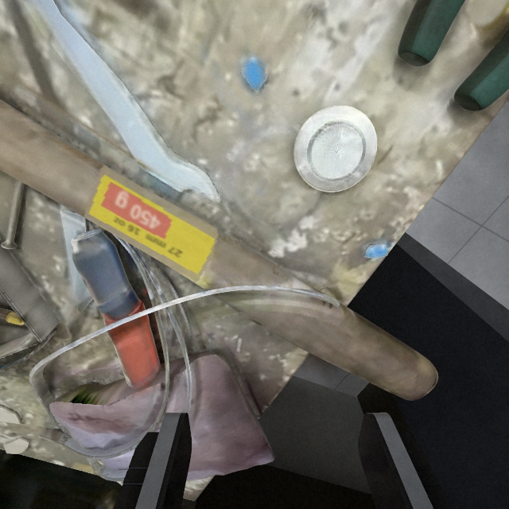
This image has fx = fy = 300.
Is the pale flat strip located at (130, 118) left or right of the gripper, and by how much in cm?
Left 6.4 centimetres.
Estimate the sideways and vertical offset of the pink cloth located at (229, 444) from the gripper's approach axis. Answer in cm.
Left 2.5 centimetres / down 11.0 centimetres.
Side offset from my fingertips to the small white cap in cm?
Right 3.3 centimetres.
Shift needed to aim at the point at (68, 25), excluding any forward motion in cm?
Left 8.4 centimetres / up 13.3 centimetres.
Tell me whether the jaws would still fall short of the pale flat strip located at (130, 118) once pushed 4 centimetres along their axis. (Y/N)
Y.
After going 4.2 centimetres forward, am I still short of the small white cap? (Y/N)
Y.
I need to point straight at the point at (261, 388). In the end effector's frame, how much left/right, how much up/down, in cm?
Left 0.2 centimetres / down 7.9 centimetres.
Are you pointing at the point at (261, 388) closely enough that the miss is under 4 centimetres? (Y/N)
N.
